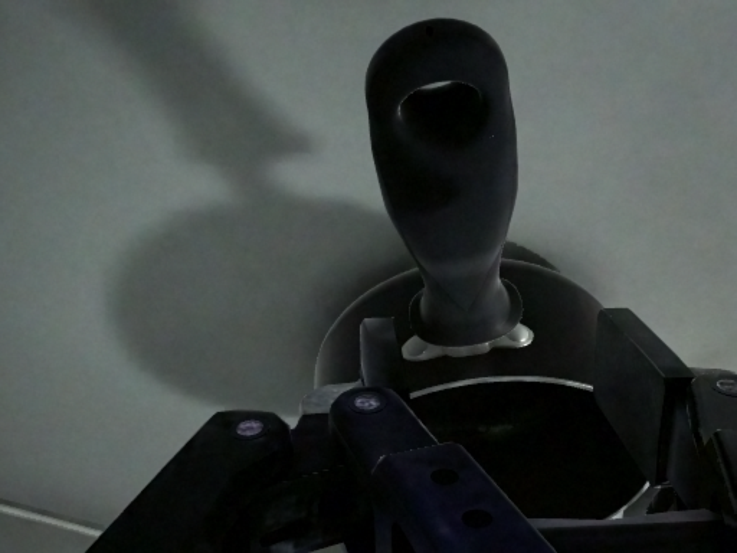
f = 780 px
Q: distance between the spot at pixel [402, 212] and the spot at pixel [231, 294]? Report lengths in cm. Answer in a sentence. Answer: As the crow flies, the spot at pixel [402, 212] to the spot at pixel [231, 294] is 17.7 centimeters.
How far from the camera would you say the spot at pixel [128, 82] is? Report lengths in cm. Answer in a sentence. Answer: Relative to the camera, the spot at pixel [128, 82] sits at a depth of 26.7 centimeters.
Does the spot at pixel [402, 212] or the spot at pixel [369, 241] sit farther from the camera? Answer in a sentence. Answer: Between the spot at pixel [402, 212] and the spot at pixel [369, 241], the greater distance from the camera belongs to the spot at pixel [369, 241].
